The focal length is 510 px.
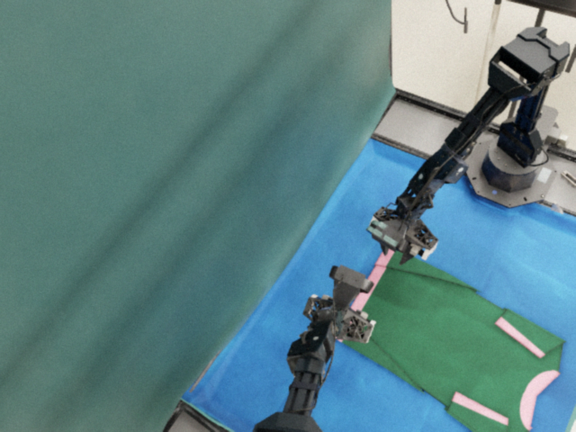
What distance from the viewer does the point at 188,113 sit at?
2.590 ft

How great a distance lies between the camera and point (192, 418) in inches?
46.77

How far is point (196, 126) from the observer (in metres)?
0.819

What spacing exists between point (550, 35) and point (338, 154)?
171.0 centimetres

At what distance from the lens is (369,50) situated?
1255 millimetres

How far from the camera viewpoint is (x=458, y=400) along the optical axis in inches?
42.98

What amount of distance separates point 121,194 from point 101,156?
0.080 meters

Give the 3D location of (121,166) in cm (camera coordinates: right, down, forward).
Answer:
(-23.5, -7.0, 71.7)

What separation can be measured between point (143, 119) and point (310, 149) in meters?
0.561

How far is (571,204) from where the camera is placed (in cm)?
126.0

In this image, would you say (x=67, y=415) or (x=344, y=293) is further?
(x=344, y=293)

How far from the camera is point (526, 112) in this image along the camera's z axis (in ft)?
3.535

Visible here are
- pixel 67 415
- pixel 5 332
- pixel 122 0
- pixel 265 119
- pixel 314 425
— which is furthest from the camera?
pixel 265 119

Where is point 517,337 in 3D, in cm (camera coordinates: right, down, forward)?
(50.7, 26.8, 112.9)

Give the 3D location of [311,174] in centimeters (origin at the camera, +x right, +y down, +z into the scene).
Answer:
(6.0, -10.5, 128.1)

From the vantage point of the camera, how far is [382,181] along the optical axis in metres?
1.389

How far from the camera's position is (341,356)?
118.9 centimetres

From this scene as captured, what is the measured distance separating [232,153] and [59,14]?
432mm

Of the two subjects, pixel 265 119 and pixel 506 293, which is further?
pixel 506 293

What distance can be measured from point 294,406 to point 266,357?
45.6 cm

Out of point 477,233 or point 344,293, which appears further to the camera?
point 477,233

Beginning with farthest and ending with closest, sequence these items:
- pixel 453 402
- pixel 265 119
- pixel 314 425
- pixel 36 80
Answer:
pixel 453 402 → pixel 265 119 → pixel 314 425 → pixel 36 80

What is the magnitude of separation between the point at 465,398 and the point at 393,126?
2.474ft
